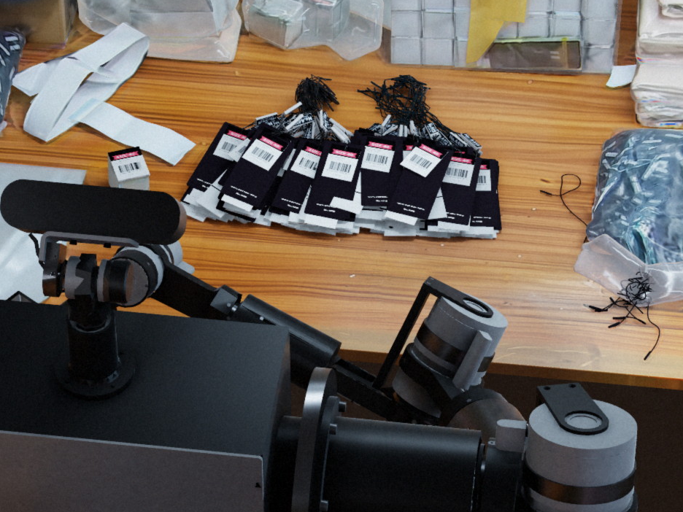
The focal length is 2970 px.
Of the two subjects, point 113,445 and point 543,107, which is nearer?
point 113,445

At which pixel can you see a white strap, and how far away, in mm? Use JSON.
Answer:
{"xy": [122, 59], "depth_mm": 3699}

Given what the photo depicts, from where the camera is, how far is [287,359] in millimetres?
2718

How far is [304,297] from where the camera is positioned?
340.3cm

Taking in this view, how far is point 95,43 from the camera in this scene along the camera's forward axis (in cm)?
366.2

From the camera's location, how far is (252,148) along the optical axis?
351.9cm

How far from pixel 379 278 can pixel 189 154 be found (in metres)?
0.31

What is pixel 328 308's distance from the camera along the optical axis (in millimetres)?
3390

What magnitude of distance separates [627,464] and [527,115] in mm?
1046

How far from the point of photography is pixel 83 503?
2.66m

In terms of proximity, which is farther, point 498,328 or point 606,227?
point 606,227

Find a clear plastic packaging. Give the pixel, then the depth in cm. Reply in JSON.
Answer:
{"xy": [293, 2], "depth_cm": 369.3}

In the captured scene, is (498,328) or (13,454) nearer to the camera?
(13,454)

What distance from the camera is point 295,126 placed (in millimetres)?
3550

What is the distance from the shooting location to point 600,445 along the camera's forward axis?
8.624ft

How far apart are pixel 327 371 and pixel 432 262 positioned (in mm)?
757

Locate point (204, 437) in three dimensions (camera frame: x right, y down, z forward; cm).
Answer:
(-12.0, 15.9, 260.8)

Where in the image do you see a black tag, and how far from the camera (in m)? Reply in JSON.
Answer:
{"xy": [417, 173], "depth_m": 3.495}

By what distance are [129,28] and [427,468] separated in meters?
1.18

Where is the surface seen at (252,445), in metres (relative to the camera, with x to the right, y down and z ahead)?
(-0.078, 0.166, 2.600)
